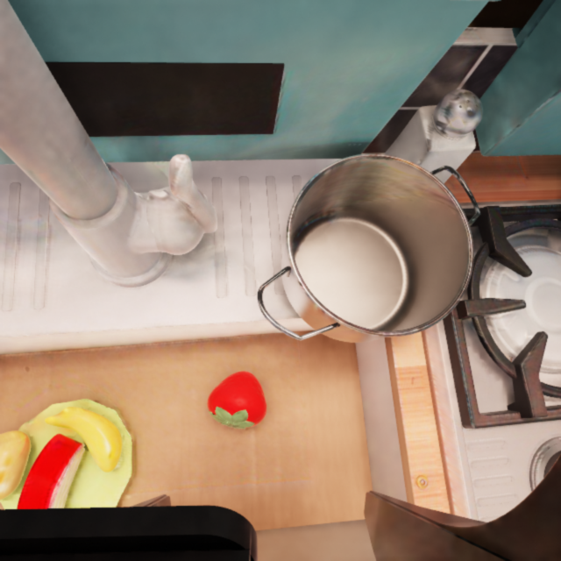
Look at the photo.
Q1. What depth does the camera see the yellow banana at x=81, y=421 at?
[A] 281 millimetres
[B] 153 millimetres
A1. [A] 281 millimetres

Q2. What's the distance from my viewpoint to the strawberry at x=225, y=400?
[A] 191 millimetres
[B] 275 millimetres
[C] 396 millimetres
A2. [B] 275 millimetres

Q3. which of the tap lever at x=173, y=222 and the silver metal pot at x=358, y=227 does the camera see from farther away
[A] the silver metal pot
[B] the tap lever
A3. [A] the silver metal pot

Q4. what is distance of the spot at x=405, y=343 to the camera
[A] 246 millimetres
[B] 124 millimetres
A4. [A] 246 millimetres

Q5. Let me know the depth of the spot at x=483, y=19.
[A] 255 millimetres
[B] 91 millimetres
[C] 128 millimetres
[D] 181 millimetres
A5. [A] 255 millimetres

Q6. Is the spot at x=493, y=533 in front of the spot at x=369, y=198, as seen from the camera?
[A] Yes
[B] No
A6. [A] Yes

